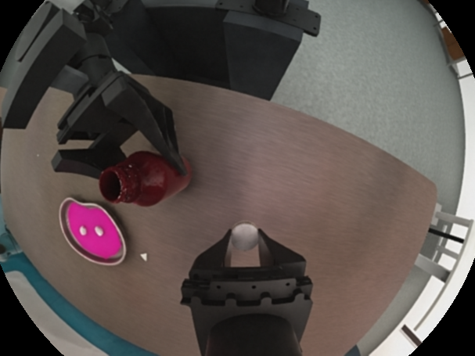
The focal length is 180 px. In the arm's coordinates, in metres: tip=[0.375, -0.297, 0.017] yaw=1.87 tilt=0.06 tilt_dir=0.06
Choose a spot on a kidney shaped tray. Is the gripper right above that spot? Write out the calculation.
Kidney shaped tray: pixel (64, 205)
Going straight down, the gripper lands at: (243, 216)
Gap right in the image ≈ -0.365 m
Gap up in the image ≈ -0.008 m, after correcting for the viewing angle (in raw pixels, the point is above the landing spot)
Image right, in the arm's axes = (cos(yaw), sin(yaw)) = (cos(1.87), sin(1.87)) = (-0.295, 0.956)
Image up, in the arm's axes = (-sin(yaw), cos(yaw)) = (-0.956, -0.295)
Move = gap right × image right + gap up × image up = -0.365 × (-0.295, 0.956) + (-0.008) × (-0.956, -0.295) = (0.115, -0.347) m
Target = tip + move = (0.375, -0.297) + (0.115, -0.347) = (0.490, -0.644) m
Length of the move = √(0.115² + (-0.347)²) = 0.366 m
Lined up (within 0.02 m)? 0.366 ≥ 0.02, so no
